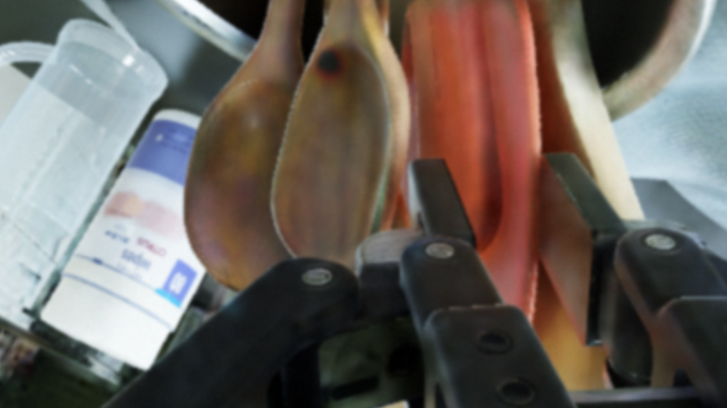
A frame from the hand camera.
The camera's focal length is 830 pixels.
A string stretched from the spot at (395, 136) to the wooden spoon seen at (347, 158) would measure 1.0 in.
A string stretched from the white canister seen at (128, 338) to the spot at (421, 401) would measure 23.3 in.
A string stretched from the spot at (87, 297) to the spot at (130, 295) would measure 1.3 in.
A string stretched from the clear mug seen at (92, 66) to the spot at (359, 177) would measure 19.2 in.
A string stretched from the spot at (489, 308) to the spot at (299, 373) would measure 1.3 in.
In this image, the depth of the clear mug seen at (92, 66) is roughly 24.8 in.
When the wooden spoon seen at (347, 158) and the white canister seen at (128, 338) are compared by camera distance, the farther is the white canister.
